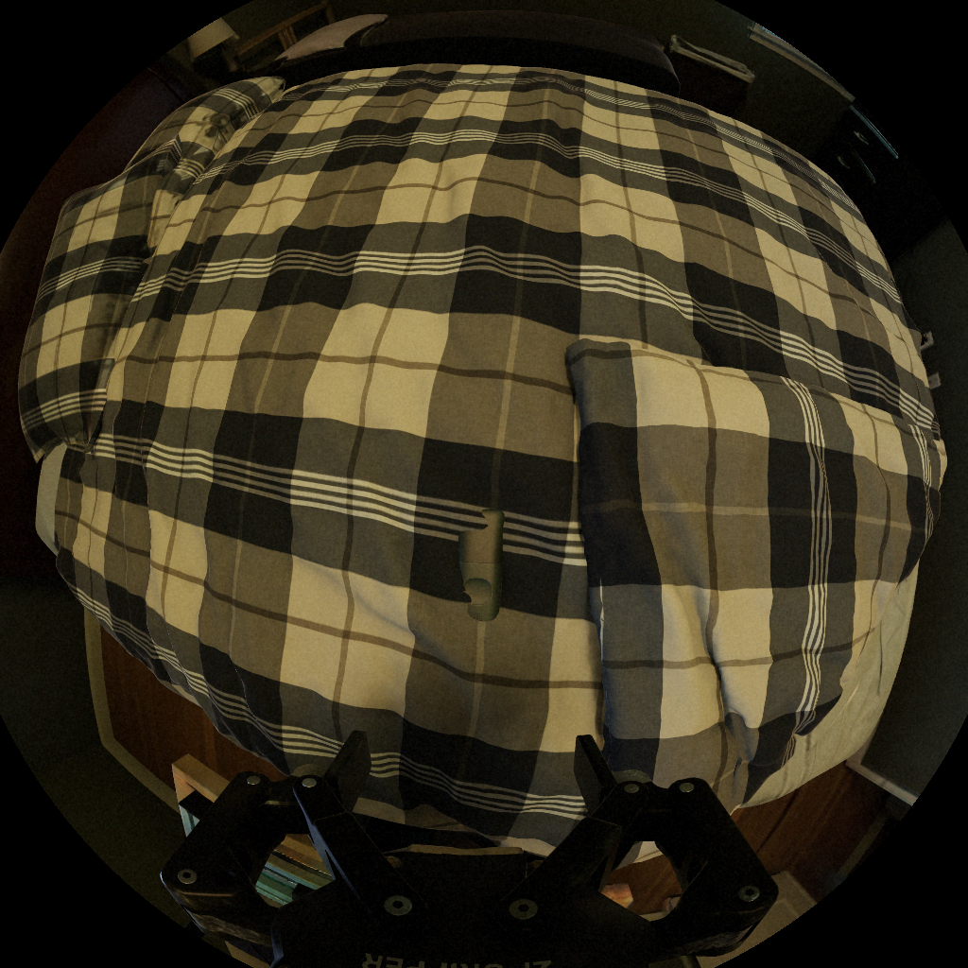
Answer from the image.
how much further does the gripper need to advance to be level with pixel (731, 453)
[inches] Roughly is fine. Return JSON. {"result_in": 6}
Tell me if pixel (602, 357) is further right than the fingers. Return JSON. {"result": true}
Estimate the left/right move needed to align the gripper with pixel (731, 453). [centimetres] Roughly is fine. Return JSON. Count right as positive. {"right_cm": 24}
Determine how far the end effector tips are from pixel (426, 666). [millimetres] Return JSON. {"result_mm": 226}
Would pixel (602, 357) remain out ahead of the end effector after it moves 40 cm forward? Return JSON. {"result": false}
